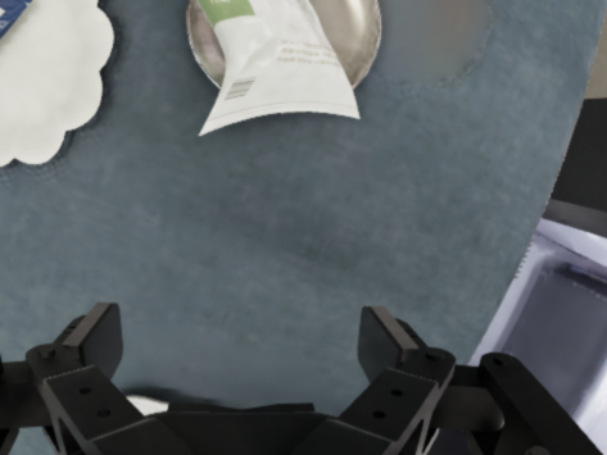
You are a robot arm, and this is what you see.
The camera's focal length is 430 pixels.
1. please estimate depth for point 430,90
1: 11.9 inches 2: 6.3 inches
1
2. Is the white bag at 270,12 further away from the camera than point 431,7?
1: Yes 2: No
2
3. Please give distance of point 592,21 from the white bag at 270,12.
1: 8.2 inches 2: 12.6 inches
2
